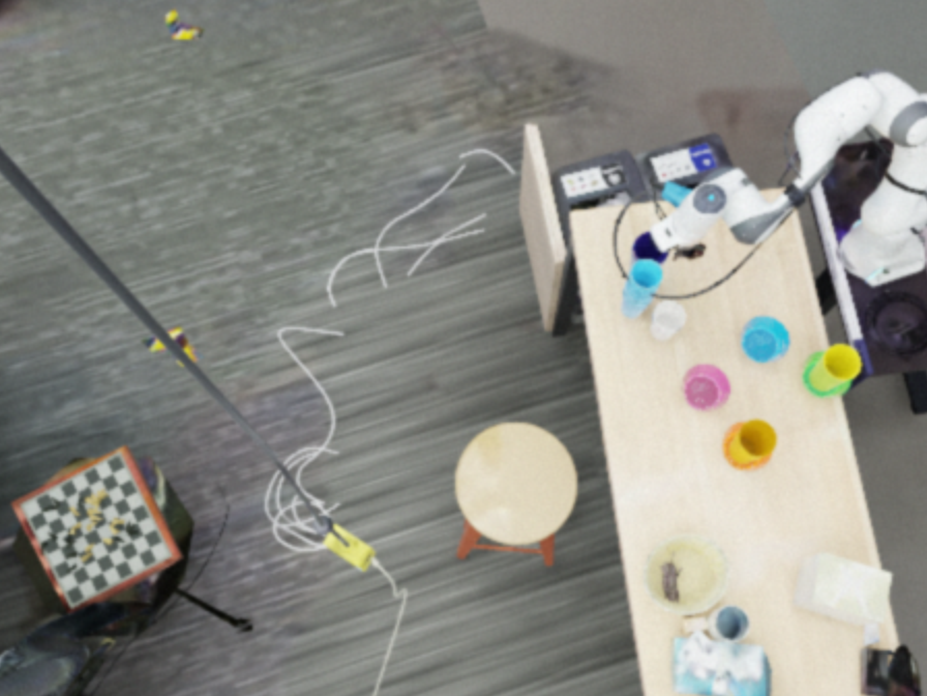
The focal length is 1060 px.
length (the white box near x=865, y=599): 0.20 meters
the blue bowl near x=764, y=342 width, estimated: 0.12 meters
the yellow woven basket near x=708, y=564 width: 0.20 meters
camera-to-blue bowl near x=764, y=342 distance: 2.68 meters
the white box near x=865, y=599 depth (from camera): 2.33 meters
